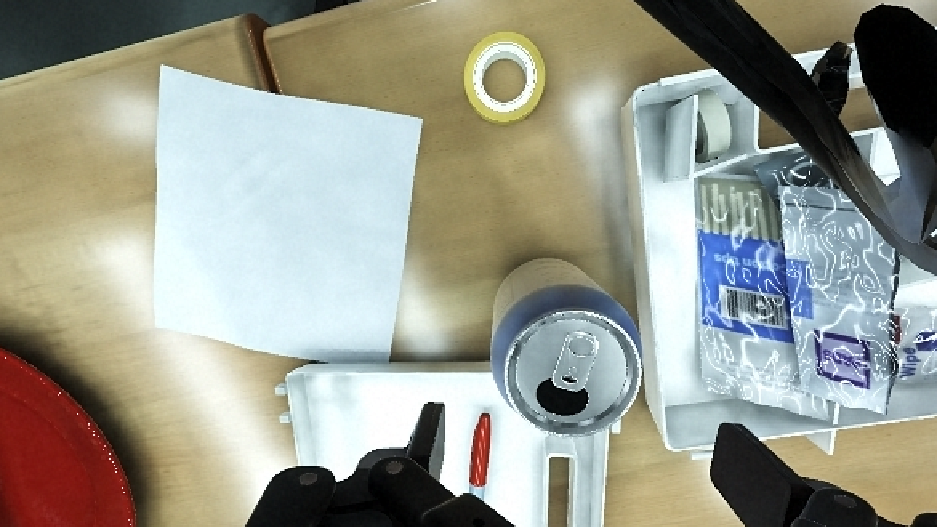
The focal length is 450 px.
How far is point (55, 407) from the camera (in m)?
0.307
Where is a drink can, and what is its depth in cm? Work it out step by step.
Location: (572, 367)
Endpoints: (507, 403), (613, 298)
Size in the image = √((613 - 507)² + (403 - 298)²) = 149 px
True size ≈ 6.1 cm
Distance from the camera = focal length × true size / size in the image = 450 × 6.1 / 149 = 18.4 cm
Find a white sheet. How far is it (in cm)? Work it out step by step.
Location: (250, 164)
Endpoints: (254, 350), (292, 96)
Size in the image = √((292 - 254)² + (350 - 96)²) = 257 px
True size ≈ 16.5 cm
Distance from the camera = focal length × true size / size in the image = 450 × 16.5 / 257 = 28.9 cm
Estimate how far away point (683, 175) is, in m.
0.239
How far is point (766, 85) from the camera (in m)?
0.067
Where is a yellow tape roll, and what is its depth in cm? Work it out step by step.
Location: (476, 71)
Endpoints: (464, 78), (544, 78)
Size in the image = 544 - 464 = 80 px
True size ≈ 4.4 cm
Distance from the camera = focal length × true size / size in the image = 450 × 4.4 / 80 = 24.8 cm
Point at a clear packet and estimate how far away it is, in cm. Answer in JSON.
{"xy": [859, 361], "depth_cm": 24.6}
